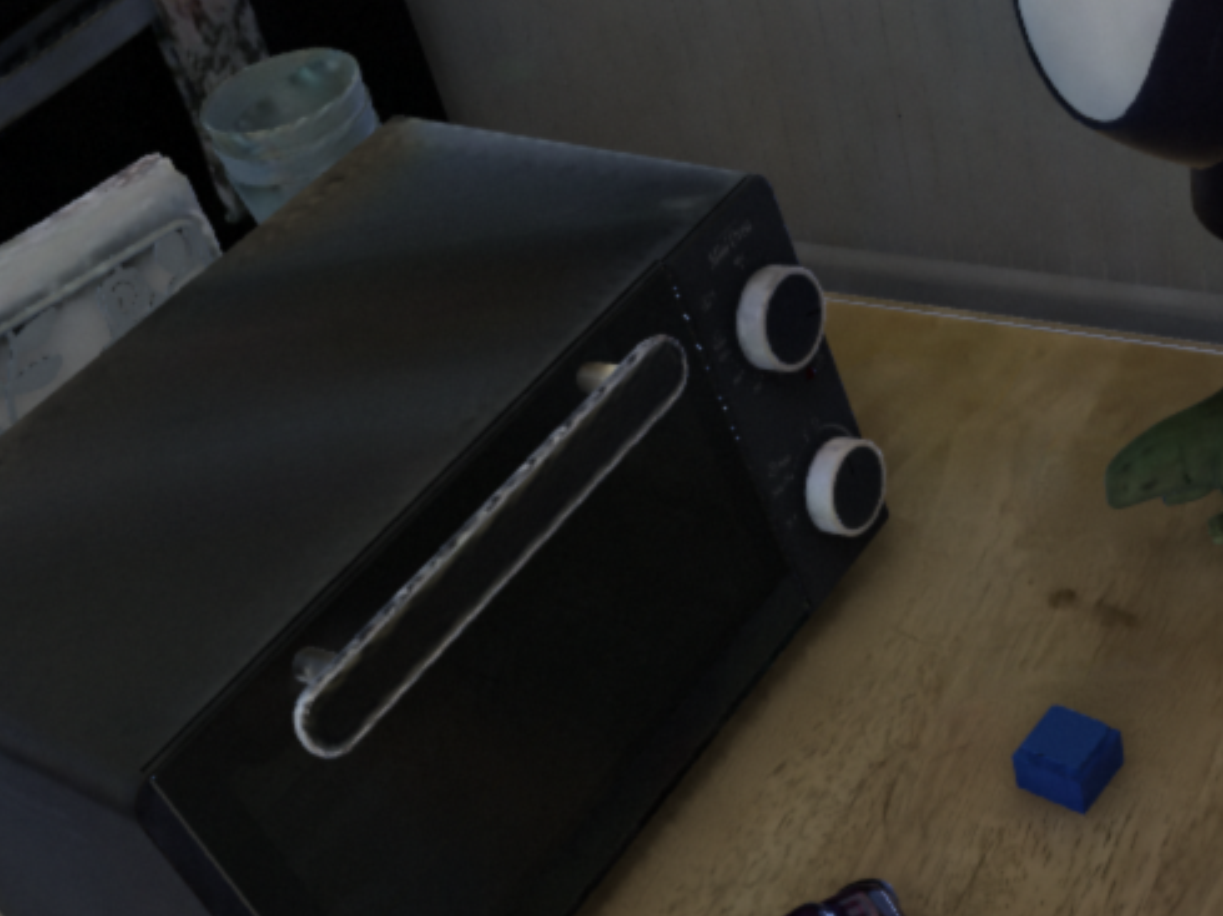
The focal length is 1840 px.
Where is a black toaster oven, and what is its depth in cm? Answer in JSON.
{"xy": [530, 530], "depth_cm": 61.8}
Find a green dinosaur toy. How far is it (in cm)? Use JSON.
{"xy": [1184, 443], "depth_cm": 72.8}
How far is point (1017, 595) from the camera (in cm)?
82.7
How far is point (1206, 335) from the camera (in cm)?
216.7
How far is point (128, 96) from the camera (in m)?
2.00
